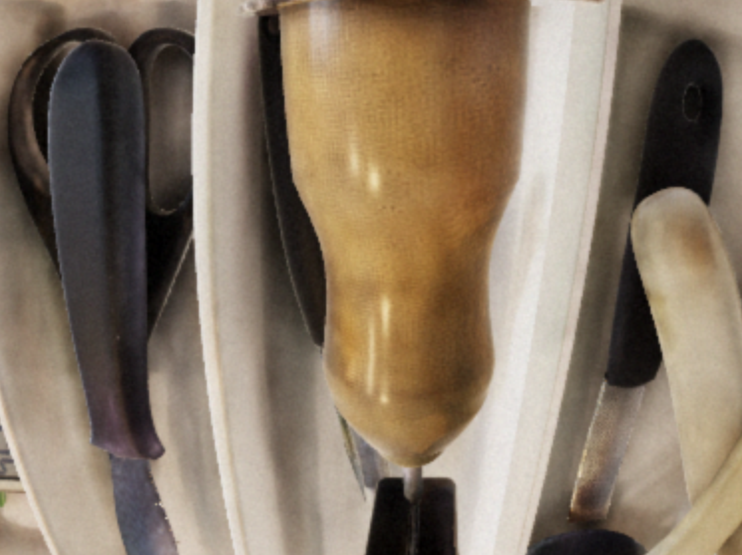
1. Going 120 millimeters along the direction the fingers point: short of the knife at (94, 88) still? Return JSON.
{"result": false}
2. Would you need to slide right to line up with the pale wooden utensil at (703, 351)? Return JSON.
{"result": true}
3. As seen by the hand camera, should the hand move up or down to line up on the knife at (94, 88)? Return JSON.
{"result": "up"}
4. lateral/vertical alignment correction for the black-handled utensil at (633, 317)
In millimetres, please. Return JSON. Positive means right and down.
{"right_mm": 70, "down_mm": -11}
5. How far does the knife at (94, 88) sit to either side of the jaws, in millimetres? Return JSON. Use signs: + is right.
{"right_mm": -93}
